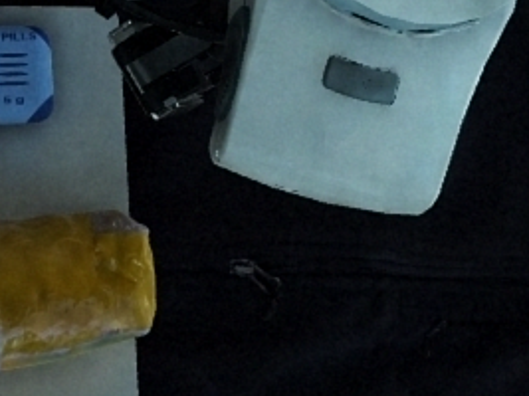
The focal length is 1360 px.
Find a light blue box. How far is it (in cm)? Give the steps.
Location: (20, 84)
Endpoints: (9, 26), (9, 124)
Size in pixels = 124 - 26 = 98 px
Physical size ≈ 5.1 cm
Depth = focal length × physical size / size in pixels = 1360 × 5.1 / 98 = 70.8 cm
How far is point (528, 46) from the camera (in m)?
0.83
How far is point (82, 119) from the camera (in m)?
0.72
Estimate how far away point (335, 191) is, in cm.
36.5
